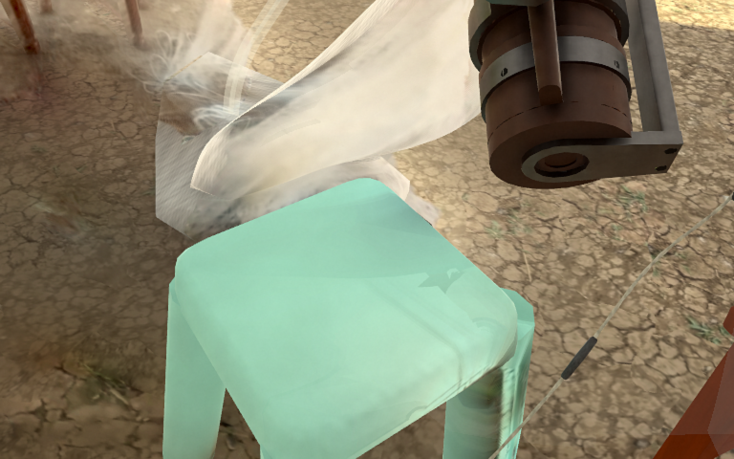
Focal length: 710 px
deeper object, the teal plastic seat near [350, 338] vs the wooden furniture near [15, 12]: wooden furniture
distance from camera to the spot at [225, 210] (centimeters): 111.7
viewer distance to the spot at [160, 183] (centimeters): 122.5
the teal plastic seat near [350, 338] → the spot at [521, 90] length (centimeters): 29.6
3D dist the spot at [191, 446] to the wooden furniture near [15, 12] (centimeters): 124.8
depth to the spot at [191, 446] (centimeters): 77.5
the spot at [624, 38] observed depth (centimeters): 34.8
